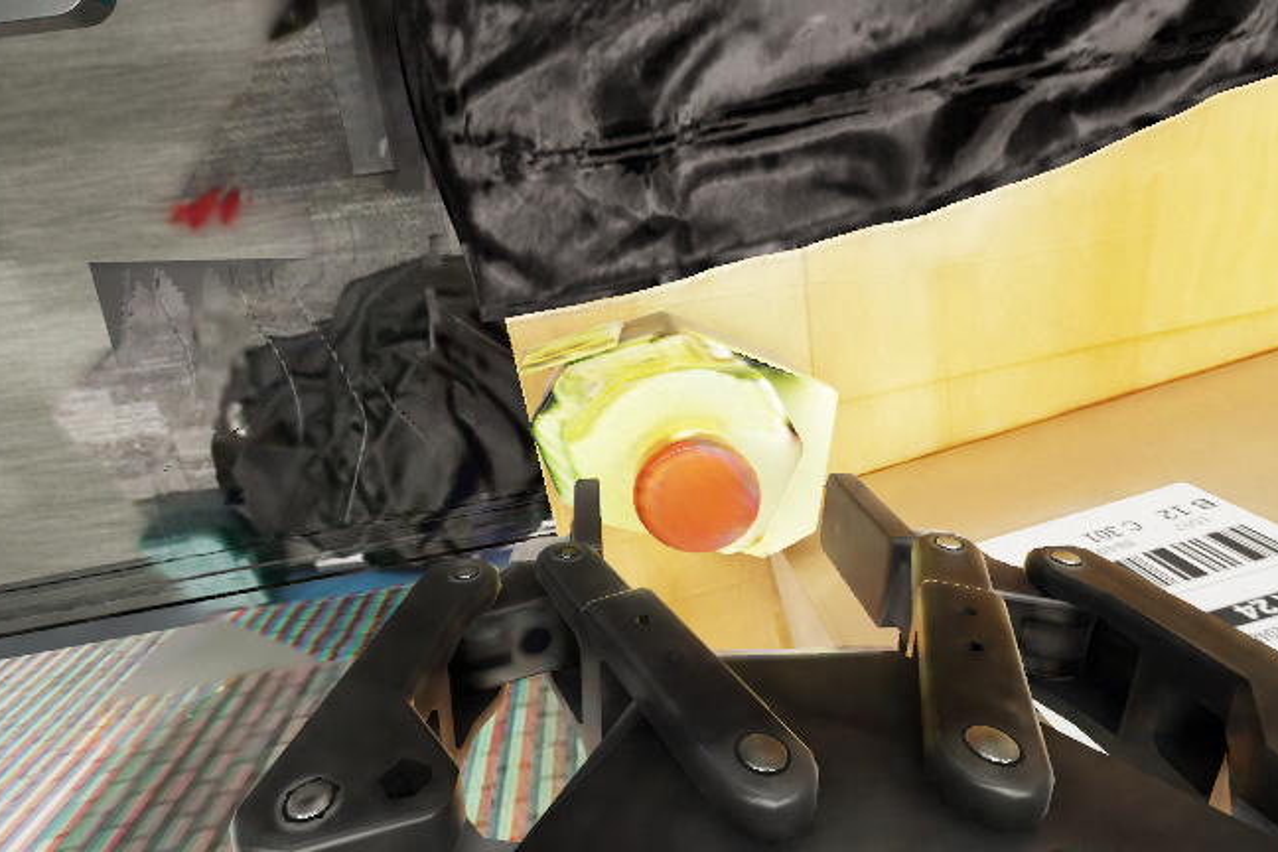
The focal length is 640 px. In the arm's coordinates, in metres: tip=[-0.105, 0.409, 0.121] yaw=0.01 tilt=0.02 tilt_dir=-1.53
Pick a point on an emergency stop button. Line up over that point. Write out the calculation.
Emergency stop button: at (675, 444)
Spot straight below the gripper: (693, 459)
Error right in the image ≈ -0.006 m
Error up in the image ≈ 0.004 m
Image right, in the arm's axes = (cos(yaw), sin(yaw)) = (cos(0.01), sin(0.01)) = (1.000, 0.010)
Image up, in the arm's axes = (-sin(yaw), cos(yaw)) = (-0.010, 1.000)
Move = error right × image right + error up × image up = -0.006 × (1.000, 0.010) + 0.004 × (-0.010, 1.000) = (-0.006, 0.004) m
Goal = tip + move = (-0.105, 0.409) + (-0.006, 0.004) = (-0.111, 0.413) m
Length of the move = √((-0.006)² + 0.004²) = 0.007 m
Already lined up (within 0.02 m)? 0.007 < 0.02, so yes
